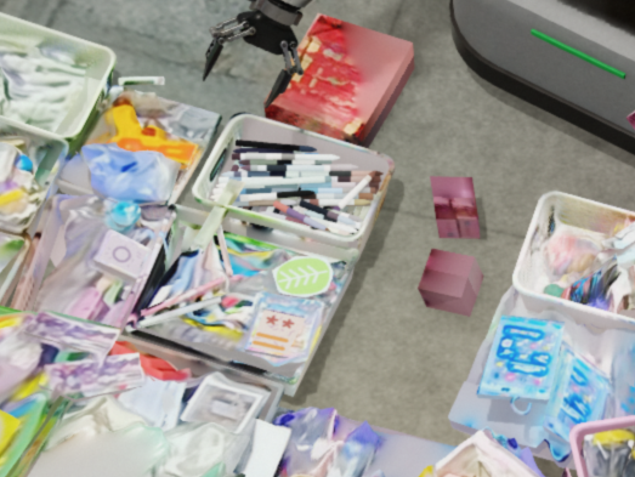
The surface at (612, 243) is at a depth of 4.5 meters.
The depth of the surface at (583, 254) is 4.5 meters.
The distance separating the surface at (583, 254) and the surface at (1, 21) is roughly 1.0 meters.
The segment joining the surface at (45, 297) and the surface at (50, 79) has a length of 0.4 meters.
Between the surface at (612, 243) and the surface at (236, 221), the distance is 0.6 meters.
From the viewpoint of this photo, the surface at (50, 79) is 4.9 meters away.
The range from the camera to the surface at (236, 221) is 4.7 meters.
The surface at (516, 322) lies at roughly 4.4 meters from the camera.
